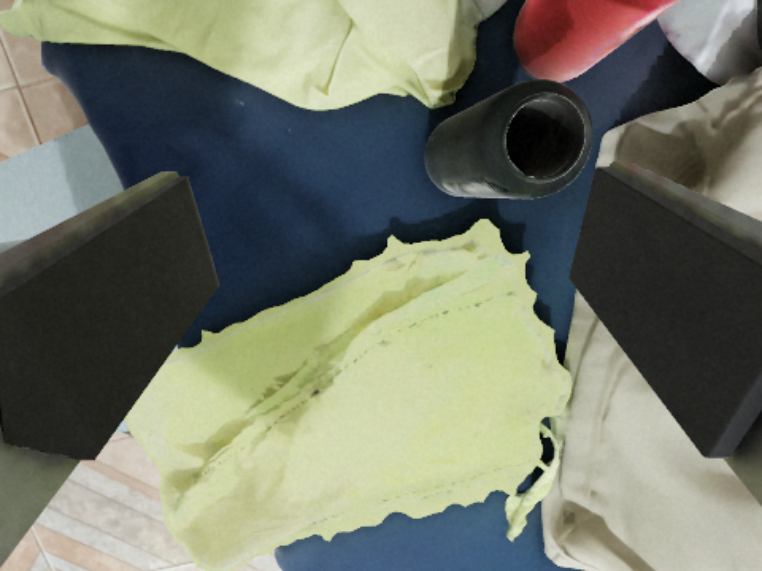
TCP to the black thread cone located at (x=461, y=160) along tool axis	0.107 meters.
the black thread cone located at (x=461, y=160) left/right of gripper	Right.
fingertip advance needed to reach the yellow green fabric strip	0.101 meters.
measured fingertip distance to point (x=469, y=311)	0.197 meters.
